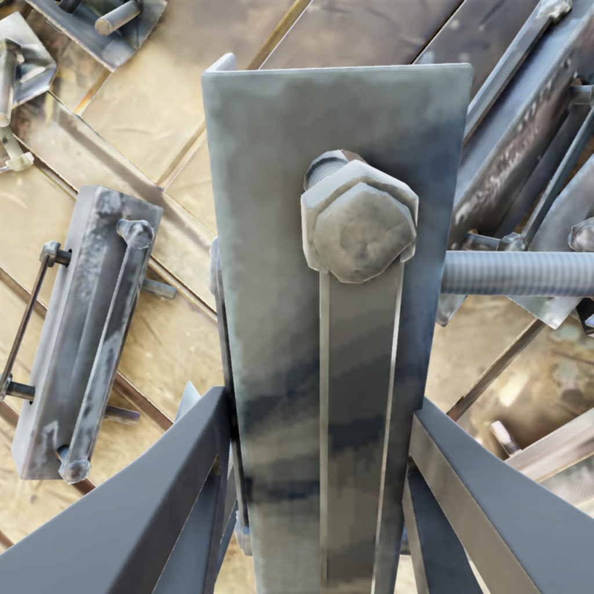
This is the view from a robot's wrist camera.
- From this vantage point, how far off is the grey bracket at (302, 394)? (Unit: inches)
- approximately 3.7 in
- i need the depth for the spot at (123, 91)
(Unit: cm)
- approximately 28.9 cm
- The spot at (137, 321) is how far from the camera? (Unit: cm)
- approximately 29.5 cm
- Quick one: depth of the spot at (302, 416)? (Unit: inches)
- approximately 3.8 in
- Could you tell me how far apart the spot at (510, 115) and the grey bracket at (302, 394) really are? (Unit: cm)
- approximately 17.7 cm
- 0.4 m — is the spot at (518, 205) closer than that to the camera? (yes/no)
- yes
